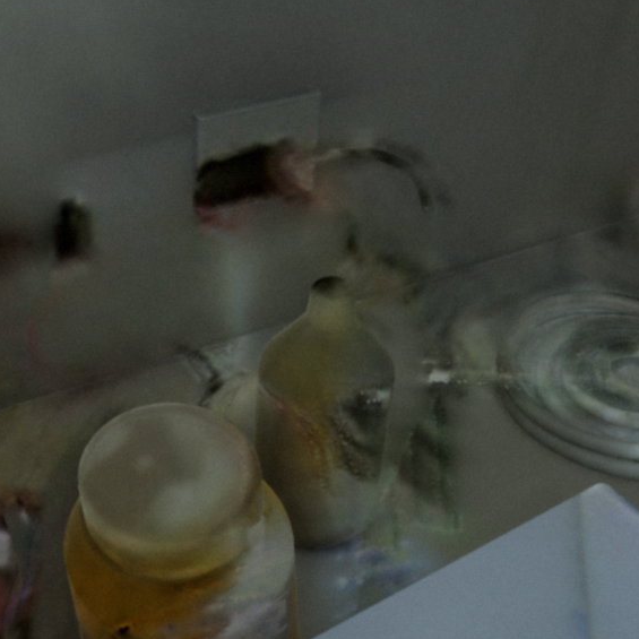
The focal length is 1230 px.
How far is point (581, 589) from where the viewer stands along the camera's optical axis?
495 mm

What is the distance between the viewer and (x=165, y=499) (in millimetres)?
562

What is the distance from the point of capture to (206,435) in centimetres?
59.6

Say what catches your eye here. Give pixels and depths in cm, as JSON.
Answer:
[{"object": "bottle", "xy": [325, 347], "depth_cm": 69.4}]

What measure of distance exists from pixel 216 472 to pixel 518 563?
0.15 m

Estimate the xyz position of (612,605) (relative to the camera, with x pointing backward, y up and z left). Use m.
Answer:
(-0.490, -0.109, -0.110)

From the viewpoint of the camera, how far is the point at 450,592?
1.605ft

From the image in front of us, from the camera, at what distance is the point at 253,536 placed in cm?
57.4

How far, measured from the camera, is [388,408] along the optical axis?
0.73 m

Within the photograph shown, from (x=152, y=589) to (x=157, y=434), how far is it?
77mm

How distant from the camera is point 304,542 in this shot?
2.492 ft

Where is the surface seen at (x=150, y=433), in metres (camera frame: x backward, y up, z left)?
(-0.595, -0.055, 0.082)

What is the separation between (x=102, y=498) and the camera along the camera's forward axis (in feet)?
1.84
